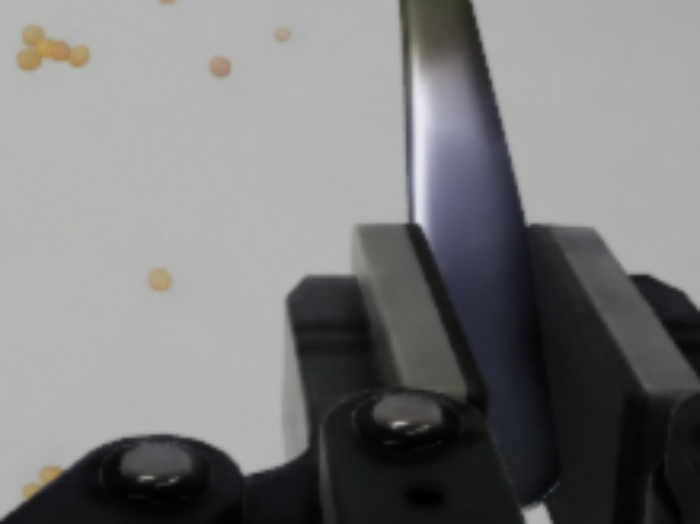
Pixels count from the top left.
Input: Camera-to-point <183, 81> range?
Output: 333 millimetres.
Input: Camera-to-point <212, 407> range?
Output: 323 millimetres.
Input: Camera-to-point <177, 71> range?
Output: 333 millimetres.
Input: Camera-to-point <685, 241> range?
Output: 341 millimetres.
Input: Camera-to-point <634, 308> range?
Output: 146 millimetres.
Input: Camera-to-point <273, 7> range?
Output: 337 millimetres.
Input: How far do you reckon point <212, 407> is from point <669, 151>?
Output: 104 millimetres.
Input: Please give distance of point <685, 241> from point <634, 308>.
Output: 199 millimetres.
